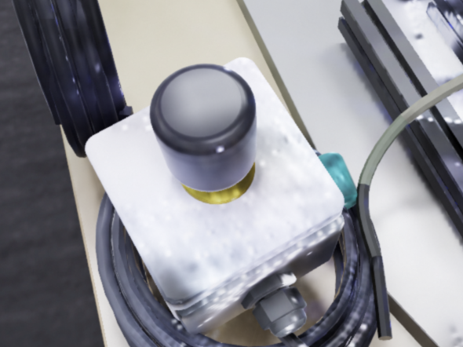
Can the hand, opened 0.058 metres, get around the emergency stop button box?
Answer:
no
Depth reading at the emergency stop button box?
Answer:
From the lens, the emergency stop button box is about 0.221 metres away.
